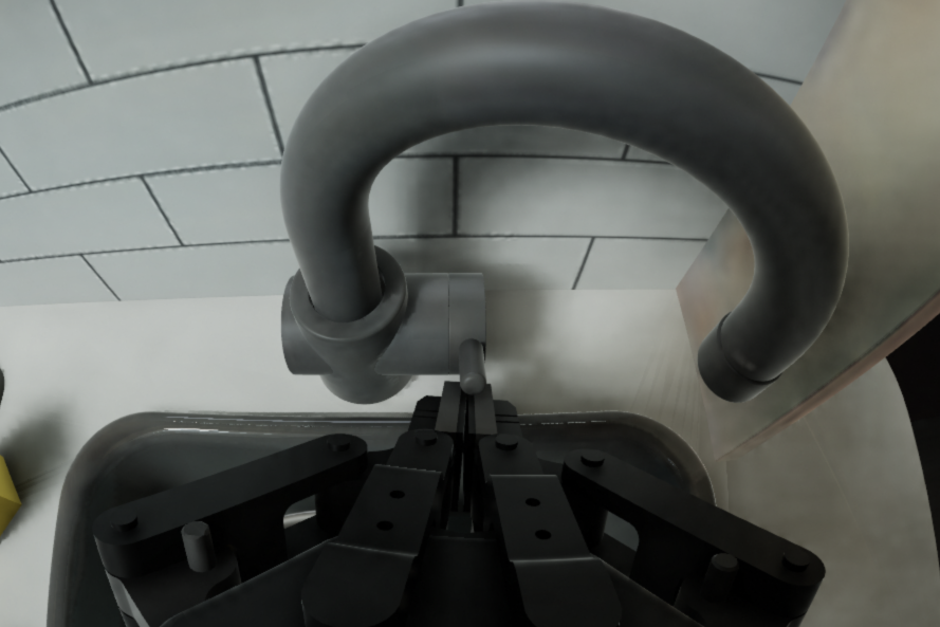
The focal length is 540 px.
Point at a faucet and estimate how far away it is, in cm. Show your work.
Pixel: (381, 368)
Edges: (281, 325), (449, 325)
Apparent size = 449 - 281 = 168 px
Physical size: about 5.0 cm
Depth = focal length * physical size / apparent size = 540 * 5.0 / 168 = 16.1 cm
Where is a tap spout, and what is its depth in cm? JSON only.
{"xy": [421, 81], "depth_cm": 7.2}
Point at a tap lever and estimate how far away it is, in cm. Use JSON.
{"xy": [473, 338], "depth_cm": 15.7}
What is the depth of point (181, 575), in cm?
7.3
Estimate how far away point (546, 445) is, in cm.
17.9
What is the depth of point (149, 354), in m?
0.194
